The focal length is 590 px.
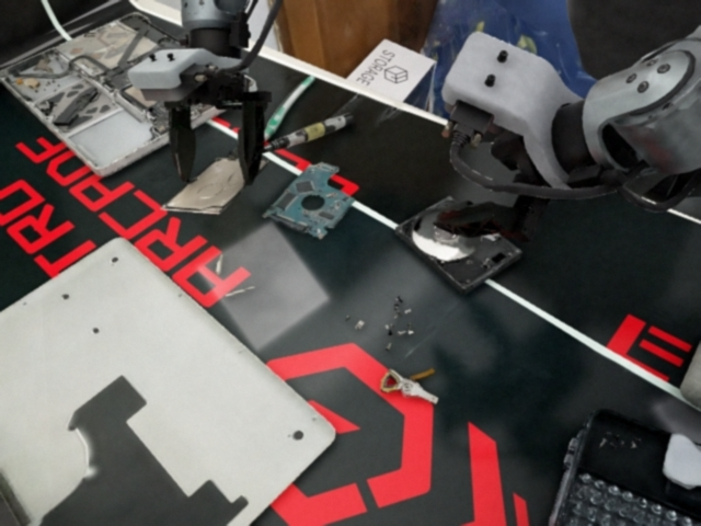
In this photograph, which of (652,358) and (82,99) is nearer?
(652,358)

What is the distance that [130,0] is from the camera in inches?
37.70

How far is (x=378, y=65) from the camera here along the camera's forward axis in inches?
59.44

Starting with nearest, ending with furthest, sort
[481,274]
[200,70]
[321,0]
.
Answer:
[200,70] → [481,274] → [321,0]

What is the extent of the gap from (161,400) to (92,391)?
0.202 ft

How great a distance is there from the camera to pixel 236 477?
1.383 feet

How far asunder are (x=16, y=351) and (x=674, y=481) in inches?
20.38

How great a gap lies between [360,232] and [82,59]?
522 mm

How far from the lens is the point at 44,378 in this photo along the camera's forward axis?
1.619 ft

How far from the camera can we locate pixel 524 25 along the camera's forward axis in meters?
1.308

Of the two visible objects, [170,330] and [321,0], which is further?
[321,0]

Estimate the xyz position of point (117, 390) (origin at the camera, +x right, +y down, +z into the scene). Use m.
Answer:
(-0.190, 0.104, 0.478)

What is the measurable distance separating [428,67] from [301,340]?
1.196 m

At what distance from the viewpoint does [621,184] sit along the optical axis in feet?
1.054

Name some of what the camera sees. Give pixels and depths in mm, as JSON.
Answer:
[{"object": "silver hard drive case", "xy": [218, 176], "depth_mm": 596}, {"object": "opened laptop chassis", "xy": [105, 147], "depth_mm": 695}, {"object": "black hard drive", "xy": [464, 274], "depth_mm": 523}, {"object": "blue drive circuit board", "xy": [319, 175], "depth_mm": 631}, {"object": "silver disc", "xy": [458, 251], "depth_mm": 537}]

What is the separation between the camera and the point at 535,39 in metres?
1.289

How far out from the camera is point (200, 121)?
71.2 cm

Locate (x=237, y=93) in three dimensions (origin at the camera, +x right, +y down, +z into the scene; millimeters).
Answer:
(-107, -159, 551)
